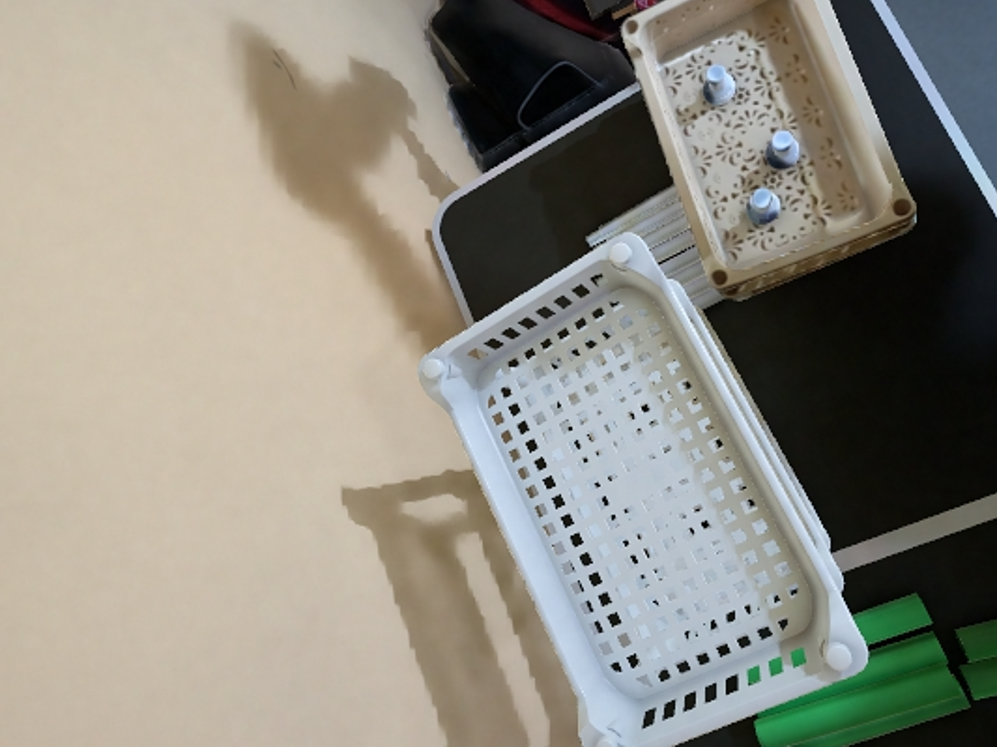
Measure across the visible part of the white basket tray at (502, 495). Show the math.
True size ≈ 27.8 cm
Edges: (524, 294), (737, 720)
Size in the image = √((737 - 524)² + (720 - 294)²) = 476 px
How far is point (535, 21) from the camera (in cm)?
122.4
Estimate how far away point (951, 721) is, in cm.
62.6
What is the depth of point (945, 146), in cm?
65.7
